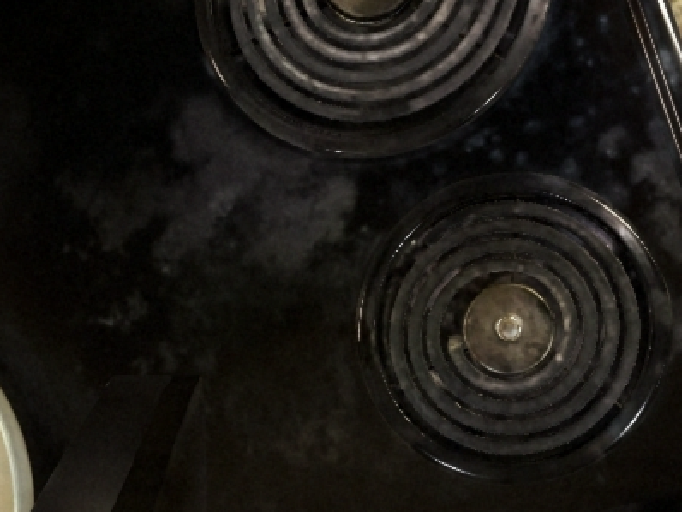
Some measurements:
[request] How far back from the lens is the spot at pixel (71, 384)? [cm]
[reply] 83.5 centimeters, roughly.
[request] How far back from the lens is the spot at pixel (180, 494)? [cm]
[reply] 9.3 centimeters, roughly.
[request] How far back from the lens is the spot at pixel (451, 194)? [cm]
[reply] 78.6 centimeters, roughly.
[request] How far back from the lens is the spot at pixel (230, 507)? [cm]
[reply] 80.1 centimeters, roughly.
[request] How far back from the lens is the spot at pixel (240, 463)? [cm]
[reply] 80.2 centimeters, roughly.
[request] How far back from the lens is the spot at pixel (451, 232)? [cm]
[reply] 79.7 centimeters, roughly.
